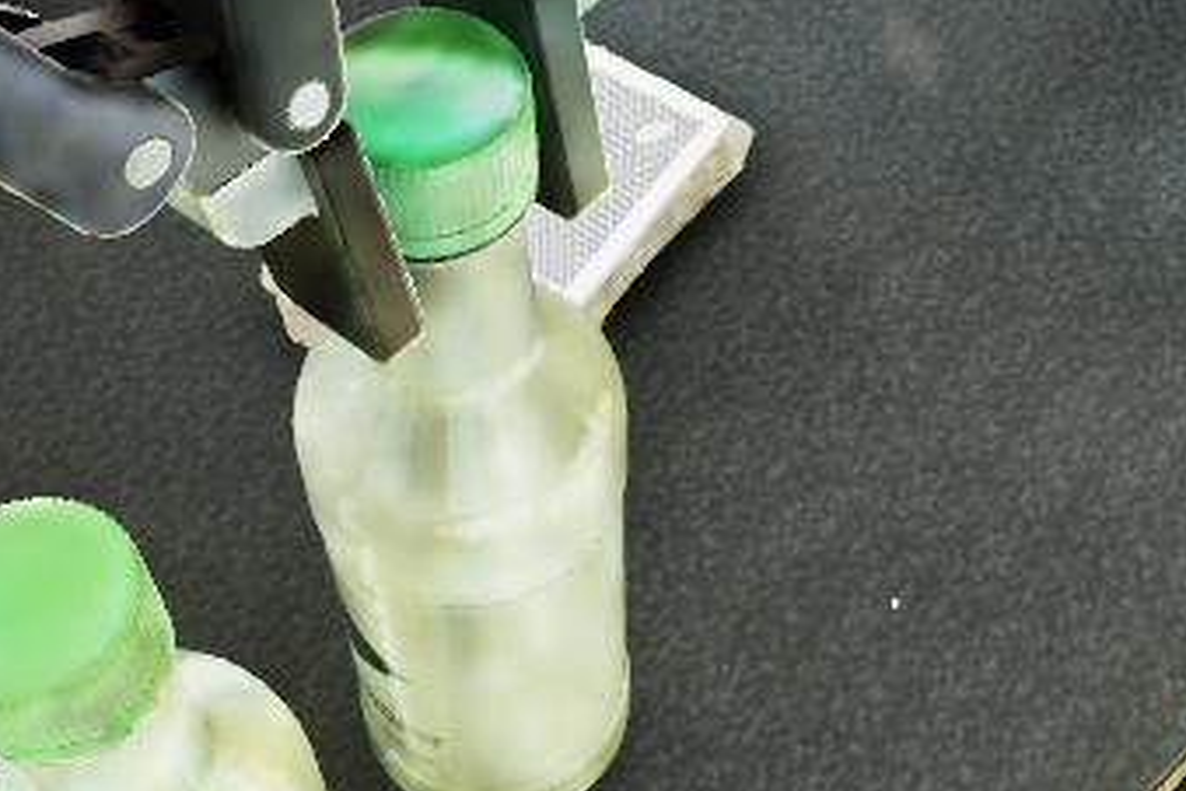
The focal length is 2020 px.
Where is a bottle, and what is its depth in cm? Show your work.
Location: (477, 673)
Endpoints: (325, 547), (625, 470)
Span in pixels = sqrt((625 - 325)^2 + (547 - 470)^2) = 310 px
Physical span: about 4.4 cm
Distance from the camera = focal length * physical span / span in pixels = 2020 * 4.4 / 310 = 28.7 cm
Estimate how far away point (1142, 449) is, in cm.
41.1
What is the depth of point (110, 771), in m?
0.24
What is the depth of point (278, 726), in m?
0.28
